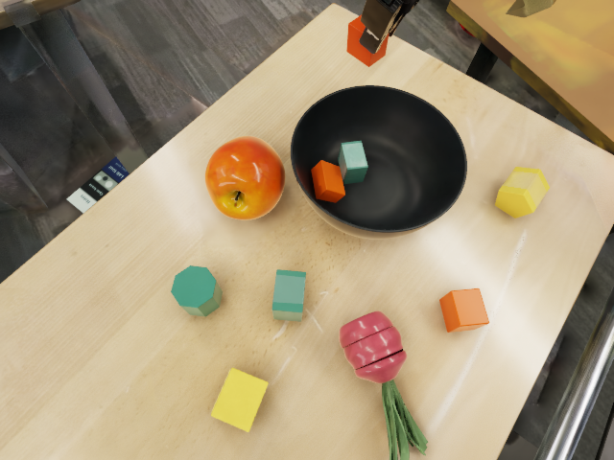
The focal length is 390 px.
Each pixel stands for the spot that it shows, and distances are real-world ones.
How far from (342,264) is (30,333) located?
298 mm

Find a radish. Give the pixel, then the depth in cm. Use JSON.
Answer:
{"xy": [369, 345], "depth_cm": 31.7}

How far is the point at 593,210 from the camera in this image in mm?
434

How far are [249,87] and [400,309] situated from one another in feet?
1.061

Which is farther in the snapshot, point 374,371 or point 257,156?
point 257,156

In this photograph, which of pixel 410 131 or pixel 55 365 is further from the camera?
pixel 410 131

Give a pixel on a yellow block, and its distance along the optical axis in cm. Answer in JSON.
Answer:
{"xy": [517, 189], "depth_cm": 40.2}

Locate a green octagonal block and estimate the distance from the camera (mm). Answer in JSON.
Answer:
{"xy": [190, 289], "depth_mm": 343}

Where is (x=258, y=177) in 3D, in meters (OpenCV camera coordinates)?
(-0.044, -0.048, 0.356)

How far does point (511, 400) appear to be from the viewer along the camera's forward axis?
34.9 centimetres

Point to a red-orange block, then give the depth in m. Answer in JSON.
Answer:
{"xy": [459, 306], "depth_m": 0.351}

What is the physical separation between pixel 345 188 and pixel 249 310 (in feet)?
0.547

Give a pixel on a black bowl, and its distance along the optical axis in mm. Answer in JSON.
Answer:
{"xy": [393, 191], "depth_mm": 431}

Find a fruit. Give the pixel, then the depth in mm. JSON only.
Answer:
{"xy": [237, 190], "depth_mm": 361}

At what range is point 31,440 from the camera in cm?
32.4

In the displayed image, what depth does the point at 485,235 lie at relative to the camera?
0.417 metres

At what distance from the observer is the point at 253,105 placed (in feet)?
1.575

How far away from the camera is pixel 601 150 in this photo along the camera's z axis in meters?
0.469

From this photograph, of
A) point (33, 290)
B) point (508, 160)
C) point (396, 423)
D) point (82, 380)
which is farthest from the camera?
point (508, 160)

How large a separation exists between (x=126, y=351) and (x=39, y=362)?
7.5 centimetres

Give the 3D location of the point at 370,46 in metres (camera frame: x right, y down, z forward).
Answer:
(0.066, -0.191, 0.407)

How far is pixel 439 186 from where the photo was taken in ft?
1.332

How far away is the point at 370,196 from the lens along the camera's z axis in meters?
0.427
